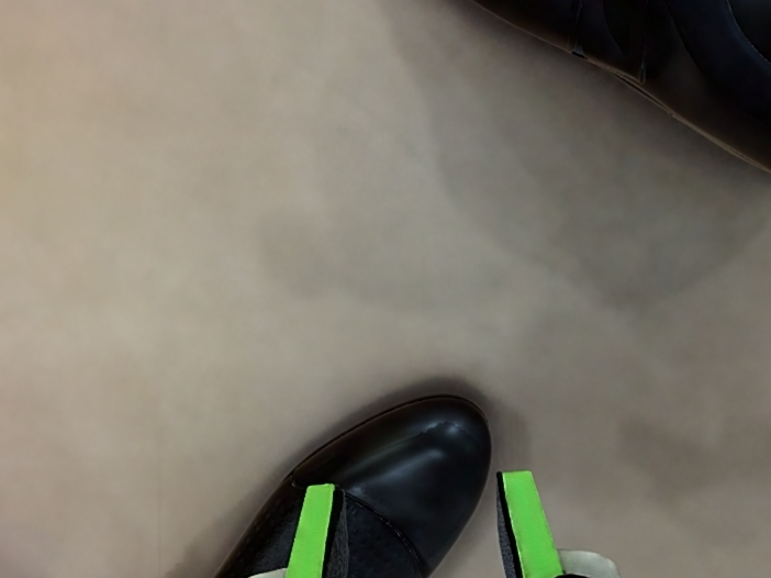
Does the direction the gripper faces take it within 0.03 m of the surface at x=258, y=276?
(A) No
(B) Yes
A
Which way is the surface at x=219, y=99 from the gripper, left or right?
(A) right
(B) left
B
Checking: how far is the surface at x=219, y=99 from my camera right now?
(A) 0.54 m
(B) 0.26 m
B
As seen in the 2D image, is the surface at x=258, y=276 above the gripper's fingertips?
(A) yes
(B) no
A
